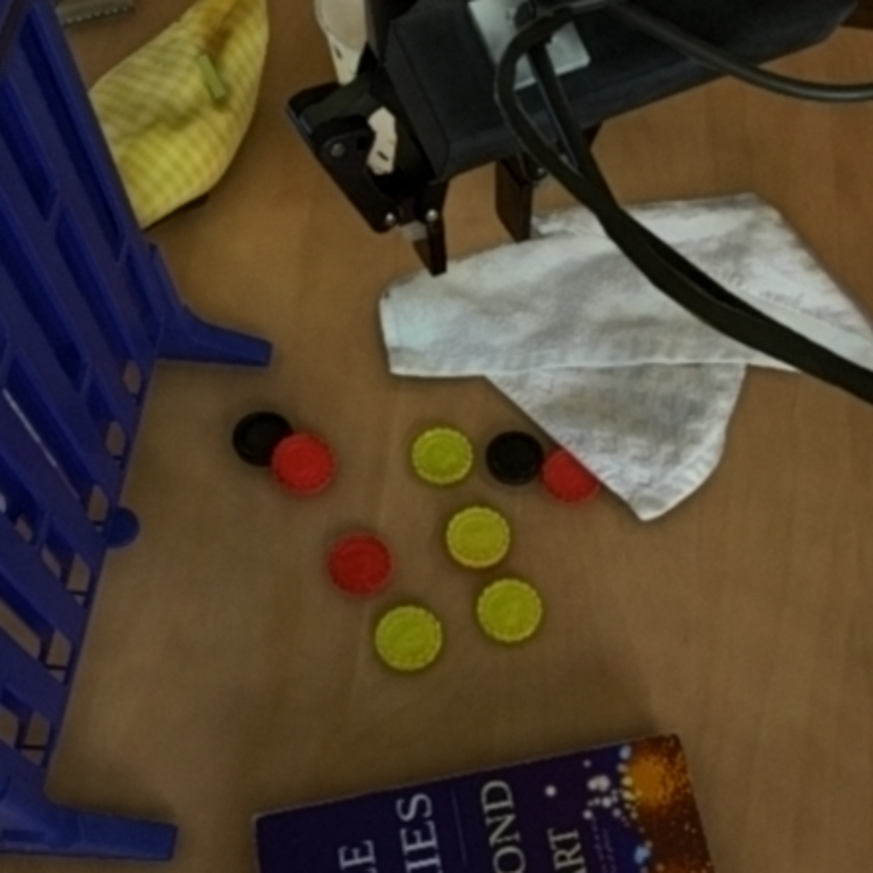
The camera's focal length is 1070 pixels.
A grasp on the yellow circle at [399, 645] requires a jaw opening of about 3.1 cm.
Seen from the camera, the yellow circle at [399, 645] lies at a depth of 52.1 cm.
